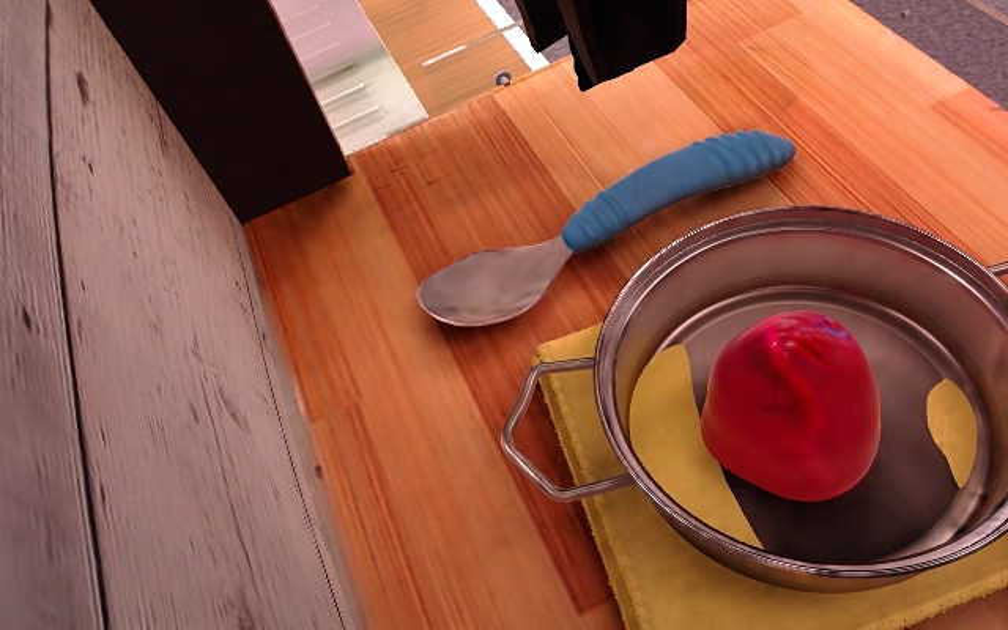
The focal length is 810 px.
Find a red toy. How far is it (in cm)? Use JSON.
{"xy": [815, 444], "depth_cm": 18.2}
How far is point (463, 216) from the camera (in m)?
0.292
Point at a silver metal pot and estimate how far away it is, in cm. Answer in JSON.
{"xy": [920, 512], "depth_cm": 19.1}
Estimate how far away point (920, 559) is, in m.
0.162
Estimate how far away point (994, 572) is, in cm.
18.0
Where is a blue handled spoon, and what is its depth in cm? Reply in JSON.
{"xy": [512, 271], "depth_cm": 27.0}
